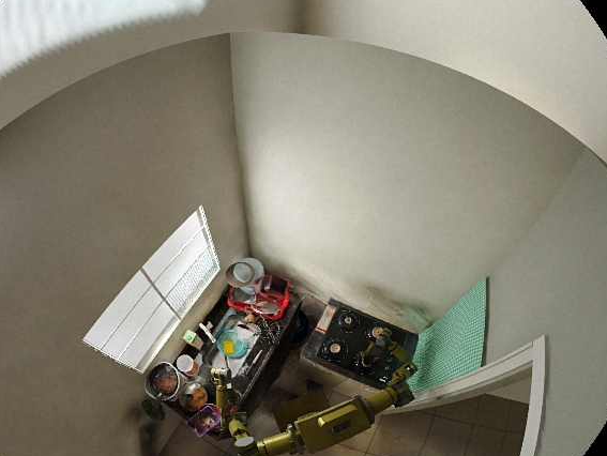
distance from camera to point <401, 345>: 176 centimeters
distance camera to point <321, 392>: 199 centimeters
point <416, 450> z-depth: 176 centimeters
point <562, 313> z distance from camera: 51 centimeters
